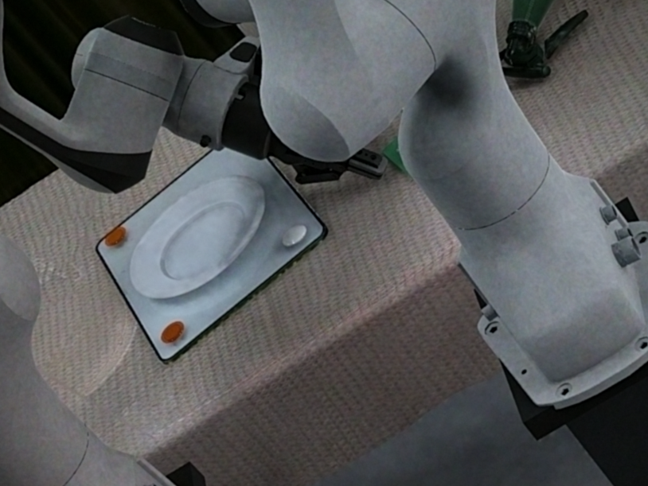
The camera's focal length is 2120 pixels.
Operator: If I'm looking through this camera, how far away is the white plate at (x=228, y=204)?
Robot: 240 cm
Operator: If I'm looking through this camera, how far away is the surface at (x=103, y=259)?
Robot: 247 cm
Operator: If I'm looking through this camera, how far away is the surface at (x=278, y=87)?
Robot: 172 cm
Operator: If I'm looking through this camera, how far away is the surface at (x=169, y=387)?
Robot: 224 cm
